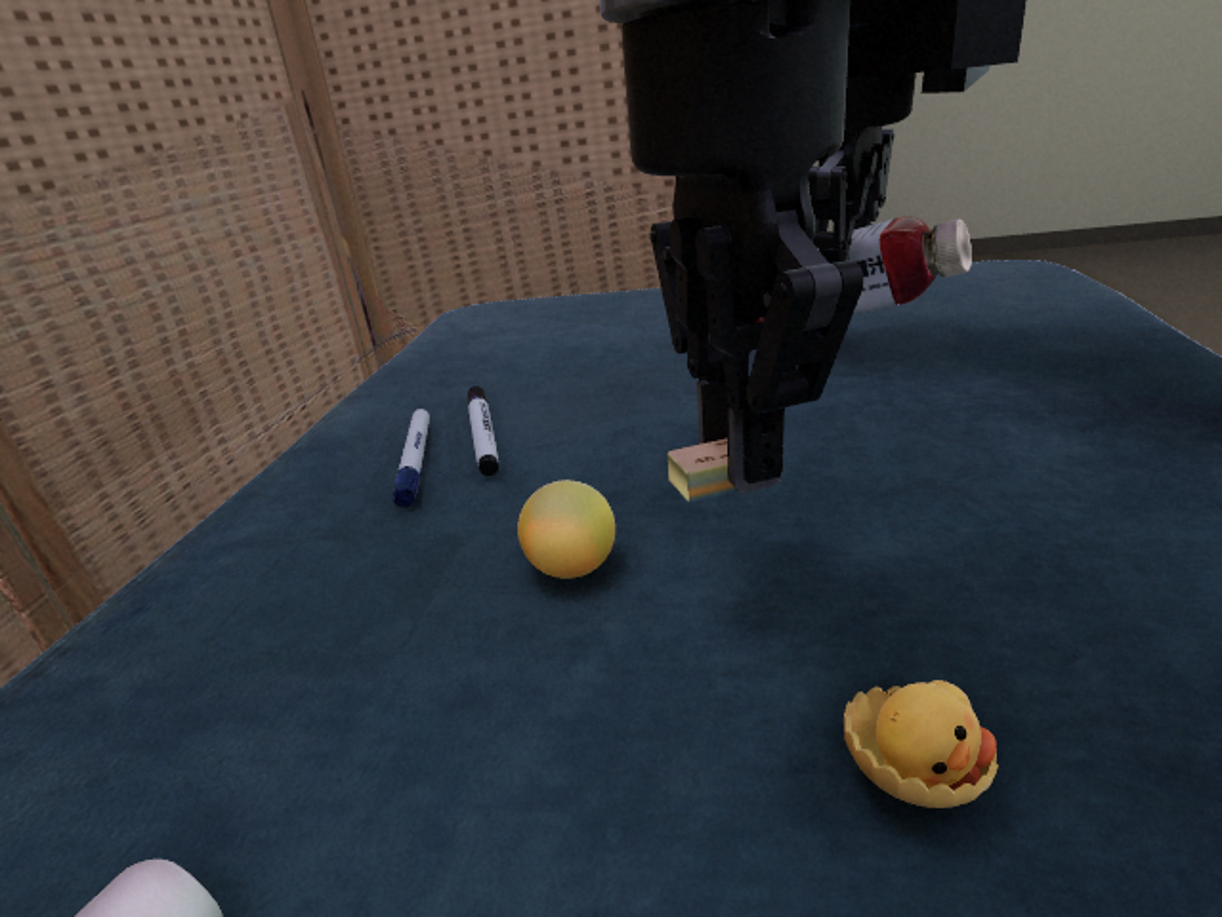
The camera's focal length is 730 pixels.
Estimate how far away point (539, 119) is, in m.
0.88
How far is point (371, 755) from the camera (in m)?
0.29
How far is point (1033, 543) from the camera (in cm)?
35.5
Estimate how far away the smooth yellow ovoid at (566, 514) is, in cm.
36.9
